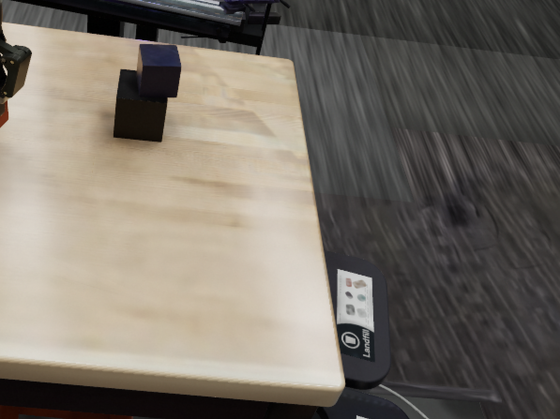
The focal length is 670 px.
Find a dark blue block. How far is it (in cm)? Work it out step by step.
Pixel: (154, 82)
Opposite edges: (158, 44), (158, 97)
Span in the image = 97 - 44 = 53 px
Physical span ~ 6.9 cm
Depth = focal length * physical span / span in the image = 670 * 6.9 / 53 = 87.2 cm
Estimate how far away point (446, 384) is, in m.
1.845
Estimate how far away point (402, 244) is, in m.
2.220
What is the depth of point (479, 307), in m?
2.063
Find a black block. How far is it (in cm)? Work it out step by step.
Pixel: (138, 119)
Opposite edges: (115, 102), (166, 108)
Span in the image = sqrt((166 - 115)**2 + (108 - 102)**2) = 51 px
Physical span ~ 6.6 cm
Depth = focal length * physical span / span in the image = 670 * 6.6 / 51 = 86.7 cm
